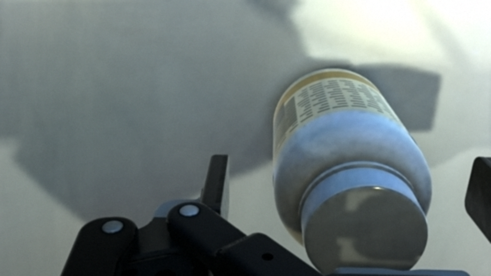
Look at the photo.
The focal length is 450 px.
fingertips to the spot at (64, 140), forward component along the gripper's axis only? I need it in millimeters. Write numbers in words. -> sixty millimetres
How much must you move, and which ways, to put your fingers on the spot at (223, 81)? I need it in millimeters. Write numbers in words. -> left fifty millimetres / up fifteen millimetres / forward fifty-seven millimetres
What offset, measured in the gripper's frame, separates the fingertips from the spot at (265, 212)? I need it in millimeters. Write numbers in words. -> left twenty-eight millimetres / down sixty millimetres / forward fifty-seven millimetres
